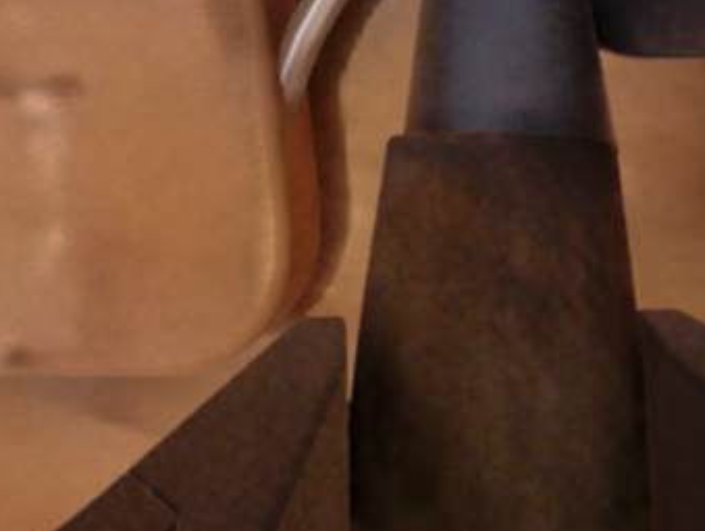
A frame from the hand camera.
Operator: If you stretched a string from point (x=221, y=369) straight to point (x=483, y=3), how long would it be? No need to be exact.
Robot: About 12 centimeters
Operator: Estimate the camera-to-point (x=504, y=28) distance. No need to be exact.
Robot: About 10 centimeters
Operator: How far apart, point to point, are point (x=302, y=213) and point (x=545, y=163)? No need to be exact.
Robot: About 9 centimeters
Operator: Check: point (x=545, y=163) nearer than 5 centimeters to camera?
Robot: No
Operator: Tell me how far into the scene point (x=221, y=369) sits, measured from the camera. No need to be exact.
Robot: About 21 centimeters
